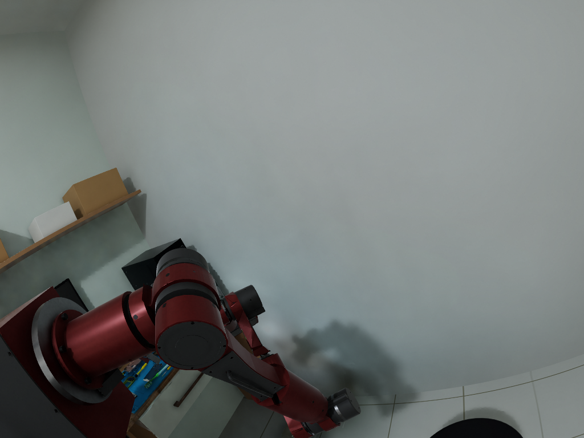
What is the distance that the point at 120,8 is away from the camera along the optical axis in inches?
38.48

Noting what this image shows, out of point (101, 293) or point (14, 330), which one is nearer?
point (14, 330)

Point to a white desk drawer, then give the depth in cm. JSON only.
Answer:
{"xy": [183, 385], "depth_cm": 92.0}

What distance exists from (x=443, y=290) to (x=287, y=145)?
793 mm

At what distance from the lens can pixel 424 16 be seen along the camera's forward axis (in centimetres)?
66.4

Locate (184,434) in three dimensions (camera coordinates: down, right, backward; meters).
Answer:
(1.218, -0.607, -1.265)

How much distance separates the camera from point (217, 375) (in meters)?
0.33

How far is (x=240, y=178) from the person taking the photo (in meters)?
1.11

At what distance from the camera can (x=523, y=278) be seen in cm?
84.8

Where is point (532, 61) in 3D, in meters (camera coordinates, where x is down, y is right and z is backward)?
(-0.476, 0.728, -0.584)

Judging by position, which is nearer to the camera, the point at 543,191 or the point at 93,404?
the point at 93,404

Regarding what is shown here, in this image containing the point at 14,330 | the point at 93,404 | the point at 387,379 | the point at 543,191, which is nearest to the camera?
the point at 14,330

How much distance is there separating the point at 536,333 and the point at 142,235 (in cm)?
202.5

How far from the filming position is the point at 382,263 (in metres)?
1.04

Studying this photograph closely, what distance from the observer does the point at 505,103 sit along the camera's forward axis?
677mm

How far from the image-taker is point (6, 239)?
81.7cm

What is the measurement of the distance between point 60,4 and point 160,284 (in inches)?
68.97

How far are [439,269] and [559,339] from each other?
0.77m
